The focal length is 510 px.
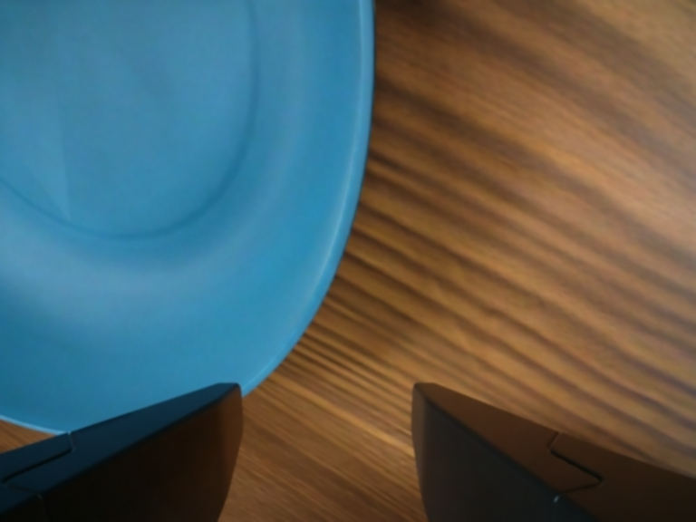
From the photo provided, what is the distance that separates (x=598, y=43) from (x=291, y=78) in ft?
0.23

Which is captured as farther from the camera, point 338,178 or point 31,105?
point 31,105

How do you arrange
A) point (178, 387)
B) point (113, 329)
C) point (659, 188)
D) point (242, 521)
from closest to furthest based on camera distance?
point (659, 188) → point (178, 387) → point (113, 329) → point (242, 521)

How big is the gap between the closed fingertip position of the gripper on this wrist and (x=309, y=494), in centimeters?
12.2

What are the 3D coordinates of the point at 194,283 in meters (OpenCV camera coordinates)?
(-0.048, 0.007, 0.161)

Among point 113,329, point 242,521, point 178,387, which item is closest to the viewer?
point 178,387

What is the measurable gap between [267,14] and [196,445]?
9.9 centimetres

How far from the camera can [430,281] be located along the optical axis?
144 mm

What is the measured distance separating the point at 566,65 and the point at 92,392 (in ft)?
0.51

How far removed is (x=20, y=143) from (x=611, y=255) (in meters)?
0.18

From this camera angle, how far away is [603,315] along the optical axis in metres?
0.13

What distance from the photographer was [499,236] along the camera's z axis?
133mm

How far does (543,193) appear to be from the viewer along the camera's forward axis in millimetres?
125

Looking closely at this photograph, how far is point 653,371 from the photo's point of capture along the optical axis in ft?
0.45

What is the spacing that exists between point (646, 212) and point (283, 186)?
0.295 ft

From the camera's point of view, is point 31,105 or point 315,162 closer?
point 315,162

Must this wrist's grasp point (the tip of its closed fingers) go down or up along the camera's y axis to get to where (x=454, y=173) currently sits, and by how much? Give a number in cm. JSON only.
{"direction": "up", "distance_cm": 4.8}

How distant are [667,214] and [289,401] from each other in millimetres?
129

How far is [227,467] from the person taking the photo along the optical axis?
0.08 meters

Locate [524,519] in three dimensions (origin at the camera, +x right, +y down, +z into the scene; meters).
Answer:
(0.016, 0.024, 0.047)

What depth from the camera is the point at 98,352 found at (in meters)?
0.17

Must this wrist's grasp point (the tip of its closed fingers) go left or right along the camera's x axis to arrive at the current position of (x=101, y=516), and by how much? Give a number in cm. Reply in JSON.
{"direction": "left", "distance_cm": 2.0}

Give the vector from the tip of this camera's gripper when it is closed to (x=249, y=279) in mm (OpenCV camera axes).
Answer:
(-25, -21, 53)

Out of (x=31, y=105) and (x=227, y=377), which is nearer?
(x=227, y=377)

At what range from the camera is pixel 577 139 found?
118mm

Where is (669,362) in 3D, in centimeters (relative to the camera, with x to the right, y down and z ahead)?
(8.4, 2.6, 13.3)

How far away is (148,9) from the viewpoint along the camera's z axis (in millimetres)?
131
